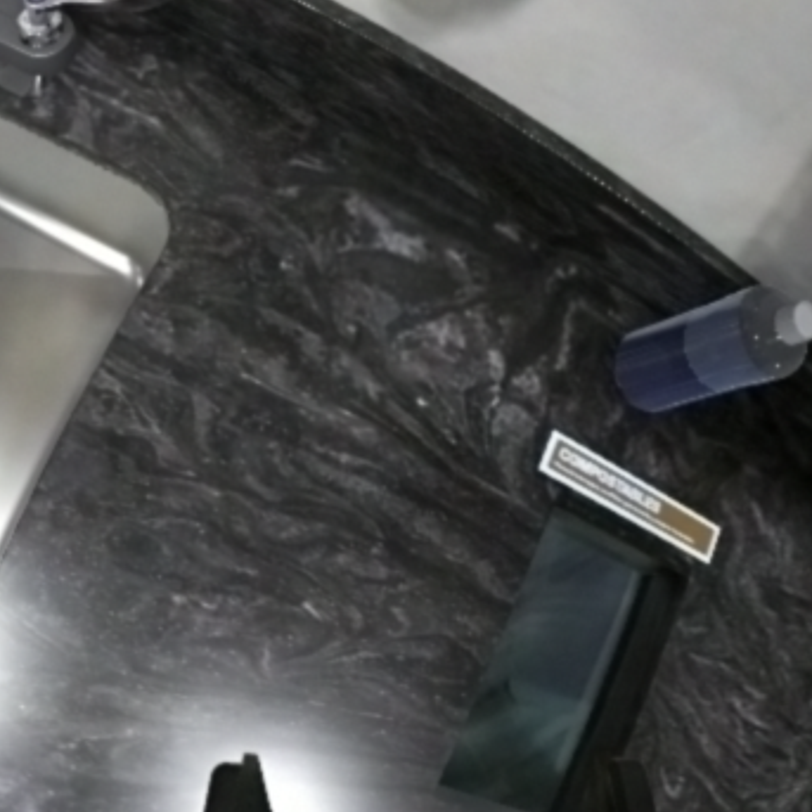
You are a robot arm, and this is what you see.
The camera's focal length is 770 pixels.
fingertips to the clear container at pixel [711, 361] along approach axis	38 cm
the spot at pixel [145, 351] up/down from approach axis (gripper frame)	down by 10 cm
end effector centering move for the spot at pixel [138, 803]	left by 18 cm, down by 33 cm
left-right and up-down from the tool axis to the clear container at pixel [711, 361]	right by 20 cm, down by 11 cm
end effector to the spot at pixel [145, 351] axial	38 cm
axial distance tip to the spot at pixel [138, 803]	19 cm
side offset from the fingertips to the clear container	right by 20 cm
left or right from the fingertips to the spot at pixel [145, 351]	left
